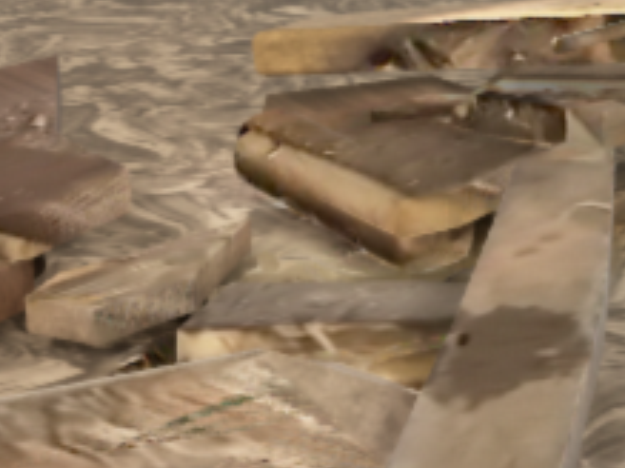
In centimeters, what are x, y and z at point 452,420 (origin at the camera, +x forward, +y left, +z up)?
(48.8, -4.1, -5.4)

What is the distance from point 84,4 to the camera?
131.8 centimetres

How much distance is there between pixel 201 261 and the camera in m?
0.647

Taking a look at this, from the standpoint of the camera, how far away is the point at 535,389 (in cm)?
50.7

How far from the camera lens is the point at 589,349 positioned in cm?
53.3

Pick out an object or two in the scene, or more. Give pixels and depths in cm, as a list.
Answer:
- long weathered board (472, 440): 47.6 cm

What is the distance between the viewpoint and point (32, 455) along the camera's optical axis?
465mm

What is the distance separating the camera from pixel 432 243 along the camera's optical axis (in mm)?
729

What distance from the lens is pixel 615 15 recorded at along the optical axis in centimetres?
72.9

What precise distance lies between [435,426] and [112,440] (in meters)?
0.093

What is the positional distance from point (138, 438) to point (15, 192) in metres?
0.186

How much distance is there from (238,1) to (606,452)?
32.94 inches

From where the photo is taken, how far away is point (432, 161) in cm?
75.1

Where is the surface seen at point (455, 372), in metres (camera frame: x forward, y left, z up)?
(0.519, -0.044, -0.043)
